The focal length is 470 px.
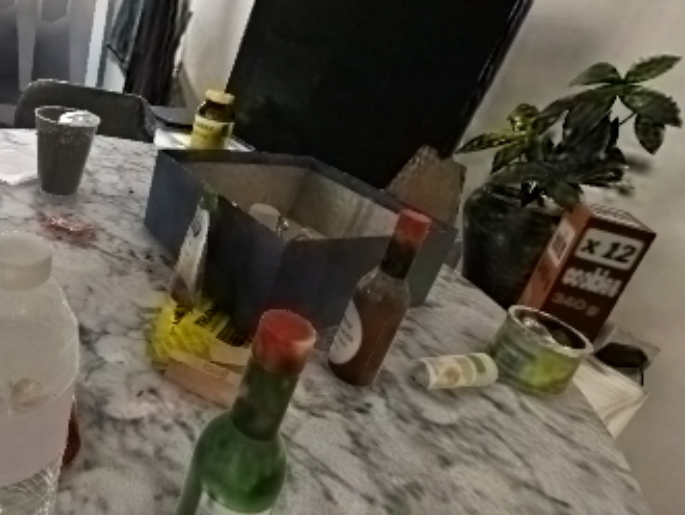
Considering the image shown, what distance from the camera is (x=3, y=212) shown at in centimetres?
50.0

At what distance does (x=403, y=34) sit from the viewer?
4.005 ft

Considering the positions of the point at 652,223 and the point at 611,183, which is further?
the point at 652,223

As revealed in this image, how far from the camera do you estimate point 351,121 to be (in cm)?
132.0

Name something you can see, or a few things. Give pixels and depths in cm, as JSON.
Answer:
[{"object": "potted plant", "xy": [492, 221], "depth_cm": 95.6}, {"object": "cookie box", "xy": [605, 237], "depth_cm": 81.7}, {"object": "green container", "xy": [526, 341], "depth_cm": 63.0}, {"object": "clear water bottle", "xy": [15, 439], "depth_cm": 16.7}, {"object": "wooden block", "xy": [192, 378], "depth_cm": 39.4}, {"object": "green bottle", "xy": [233, 499], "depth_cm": 23.6}]

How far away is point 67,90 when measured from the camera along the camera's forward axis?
1.064 m

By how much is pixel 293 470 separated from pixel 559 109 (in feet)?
2.589

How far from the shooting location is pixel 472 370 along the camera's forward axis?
571 mm

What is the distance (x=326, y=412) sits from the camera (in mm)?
458

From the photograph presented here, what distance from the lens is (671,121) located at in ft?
2.737

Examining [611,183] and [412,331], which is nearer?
[412,331]

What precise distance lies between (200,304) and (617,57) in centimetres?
109.2

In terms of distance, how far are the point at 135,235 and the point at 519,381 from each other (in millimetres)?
482

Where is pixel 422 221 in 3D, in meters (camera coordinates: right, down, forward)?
(0.049, -0.040, 0.448)

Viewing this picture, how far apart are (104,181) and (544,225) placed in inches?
29.18

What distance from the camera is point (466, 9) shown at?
112.7 cm

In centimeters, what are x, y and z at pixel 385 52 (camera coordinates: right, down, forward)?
(7.0, -54.8, 125.4)
